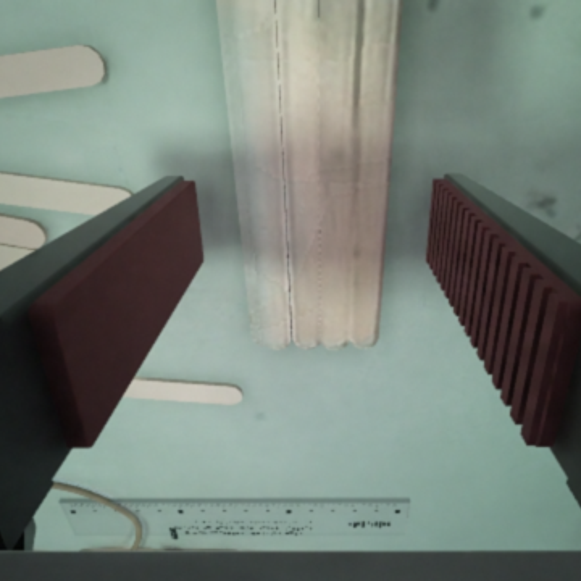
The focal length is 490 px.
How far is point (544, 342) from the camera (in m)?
0.059
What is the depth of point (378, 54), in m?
0.120
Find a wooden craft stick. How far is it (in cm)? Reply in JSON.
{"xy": [39, 196], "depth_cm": 14.3}
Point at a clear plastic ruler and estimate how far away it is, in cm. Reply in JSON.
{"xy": [263, 523], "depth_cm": 23.0}
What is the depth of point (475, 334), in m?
0.086
